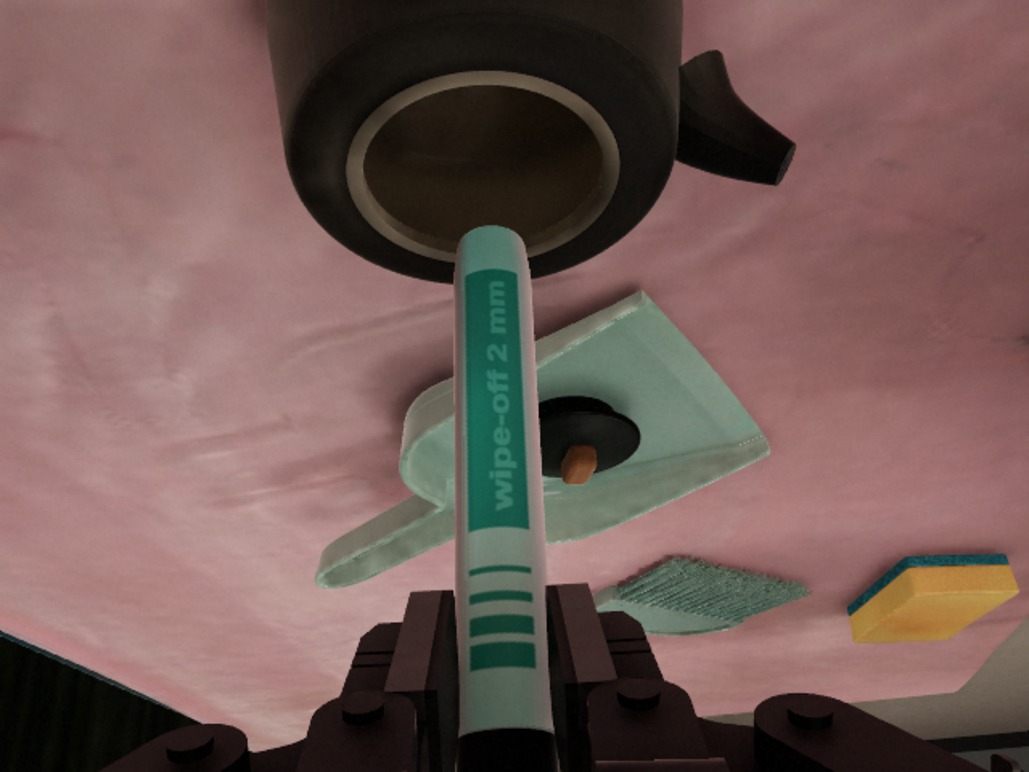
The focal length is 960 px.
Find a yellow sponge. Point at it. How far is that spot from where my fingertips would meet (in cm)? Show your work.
Where the fingertips would meet: at (503, 663), depth ≈ 14.9 cm
Yellow sponge: at (917, 602), depth ≈ 59.4 cm
Forward = object depth - fingertip depth = 59.4 - 14.9 = 44.5 cm
Right of the fingertips ≈ 25.2 cm
Down from the fingertips ≈ 9.1 cm
Straight-line distance = √(forward² + right² + down²) = √(44.5² + 25.2² + 9.1²) = 51.9 cm
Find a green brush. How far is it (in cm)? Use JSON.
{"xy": [713, 592], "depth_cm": 61.1}
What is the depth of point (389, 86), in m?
0.19
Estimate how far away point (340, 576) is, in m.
0.46
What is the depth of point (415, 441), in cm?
36.9
